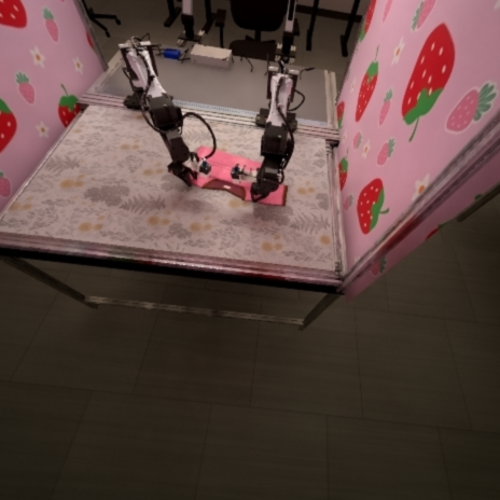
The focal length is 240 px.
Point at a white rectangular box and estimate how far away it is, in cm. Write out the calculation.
Position in the image: (214, 55)
Opposite edges: (190, 53), (231, 60)
Span in the image = sqrt((231 - 190)^2 + (60 - 53)^2) = 42 px
True span: about 22.1 cm
Depth = focal length * true span / span in the image = 240 * 22.1 / 42 = 126.3 cm
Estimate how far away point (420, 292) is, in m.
1.668
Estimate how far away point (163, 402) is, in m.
1.222
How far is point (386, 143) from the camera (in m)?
0.690
